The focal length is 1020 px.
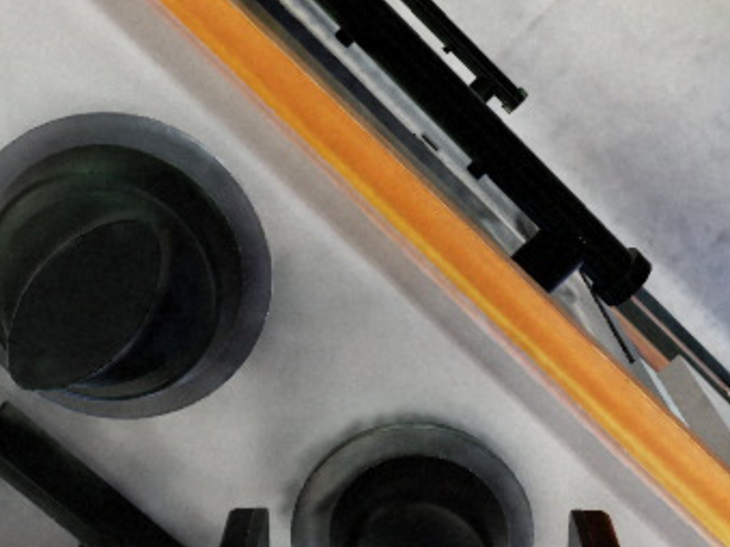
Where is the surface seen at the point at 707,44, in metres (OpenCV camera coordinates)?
(0.251, -0.169, 0.741)

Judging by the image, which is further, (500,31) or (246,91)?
(500,31)

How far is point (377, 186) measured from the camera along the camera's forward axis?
0.671ft

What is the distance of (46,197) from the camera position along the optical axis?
181 millimetres

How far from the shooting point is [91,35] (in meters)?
0.186

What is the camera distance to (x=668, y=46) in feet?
2.436

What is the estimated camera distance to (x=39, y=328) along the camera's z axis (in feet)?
0.583

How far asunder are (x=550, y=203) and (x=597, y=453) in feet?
0.253

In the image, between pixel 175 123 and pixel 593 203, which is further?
pixel 593 203

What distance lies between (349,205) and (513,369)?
0.047 m

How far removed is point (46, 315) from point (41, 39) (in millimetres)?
50

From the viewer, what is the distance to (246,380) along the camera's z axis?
0.668 feet

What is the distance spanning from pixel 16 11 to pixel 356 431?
0.332 ft

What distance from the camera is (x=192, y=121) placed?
19.0cm

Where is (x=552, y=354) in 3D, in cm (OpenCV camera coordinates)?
(3.9, 1.7, 21.4)

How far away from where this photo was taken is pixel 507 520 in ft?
0.672
